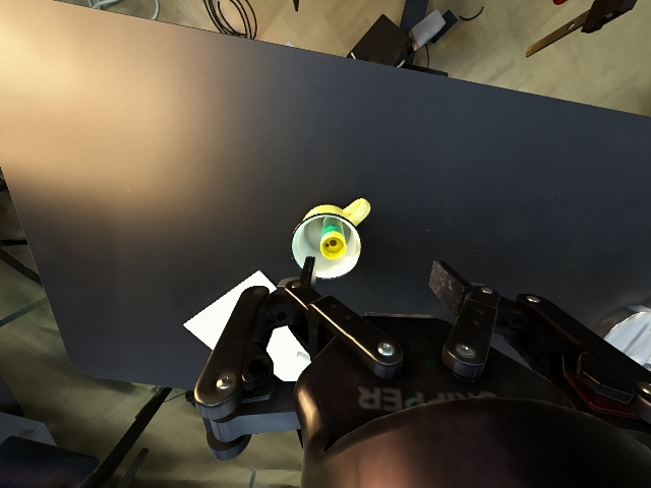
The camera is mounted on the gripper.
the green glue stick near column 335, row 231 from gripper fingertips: 9.5 centimeters
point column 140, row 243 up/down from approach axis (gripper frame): down by 6.1 centimeters
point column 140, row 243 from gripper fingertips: 42.2 centimeters
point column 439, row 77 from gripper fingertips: 28.9 centimeters
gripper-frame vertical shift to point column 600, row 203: up by 1.3 centimeters
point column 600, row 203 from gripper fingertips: 44.1 centimeters
